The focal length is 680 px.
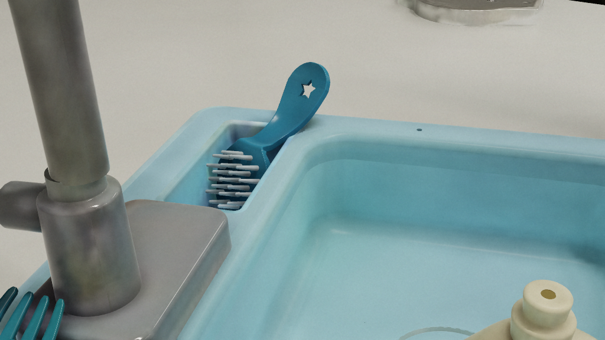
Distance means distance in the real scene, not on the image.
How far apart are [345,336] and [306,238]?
0.072m

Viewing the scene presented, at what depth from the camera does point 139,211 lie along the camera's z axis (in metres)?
0.275

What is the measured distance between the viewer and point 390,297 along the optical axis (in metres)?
0.341

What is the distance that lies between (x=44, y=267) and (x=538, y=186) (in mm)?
241

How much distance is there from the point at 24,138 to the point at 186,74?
196 mm

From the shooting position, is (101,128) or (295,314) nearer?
(101,128)

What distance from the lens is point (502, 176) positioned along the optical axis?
35.5 cm

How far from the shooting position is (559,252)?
0.363 metres

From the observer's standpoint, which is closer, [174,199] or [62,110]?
[62,110]

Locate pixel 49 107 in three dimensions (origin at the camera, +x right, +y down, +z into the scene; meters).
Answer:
(-0.071, -0.017, 0.190)

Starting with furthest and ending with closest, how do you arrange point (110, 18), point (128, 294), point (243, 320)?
point (110, 18), point (243, 320), point (128, 294)

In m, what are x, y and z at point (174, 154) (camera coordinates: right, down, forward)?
(-0.066, -0.008, 0.351)

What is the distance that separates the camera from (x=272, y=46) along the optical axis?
81.4 cm

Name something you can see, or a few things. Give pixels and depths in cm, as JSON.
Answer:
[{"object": "teal fork", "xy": [11, 334], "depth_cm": 20.6}]

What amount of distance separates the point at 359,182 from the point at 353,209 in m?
0.018

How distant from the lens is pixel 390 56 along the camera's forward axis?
77.7 cm

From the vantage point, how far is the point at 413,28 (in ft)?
2.863

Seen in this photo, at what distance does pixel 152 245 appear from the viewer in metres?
0.254
